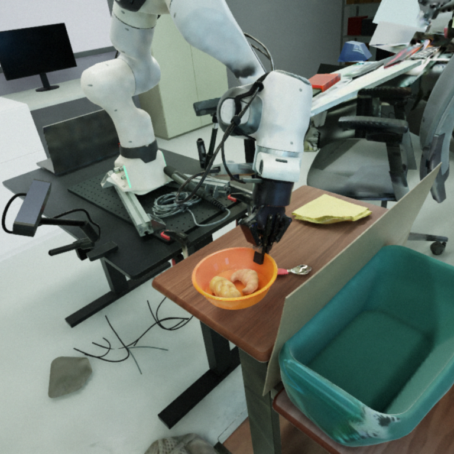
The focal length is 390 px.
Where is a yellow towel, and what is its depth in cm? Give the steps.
Location: (323, 204)
Edge pixels: (302, 206), (370, 214)
Span in the image = √((370 − 302)² + (214 − 206)²) = 68 px
Physical span ≈ 18.1 cm
Distance = focal length × physical span ÷ span in the image = 390 × 18.1 ÷ 68 = 103.8 cm
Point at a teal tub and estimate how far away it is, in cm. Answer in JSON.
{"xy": [378, 351], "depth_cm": 79.9}
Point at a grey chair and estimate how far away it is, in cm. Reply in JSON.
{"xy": [344, 160], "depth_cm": 190.9}
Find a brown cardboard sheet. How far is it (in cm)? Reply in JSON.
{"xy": [332, 272], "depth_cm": 66.1}
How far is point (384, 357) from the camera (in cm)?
78.5
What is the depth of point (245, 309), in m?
0.782
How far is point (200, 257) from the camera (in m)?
0.950
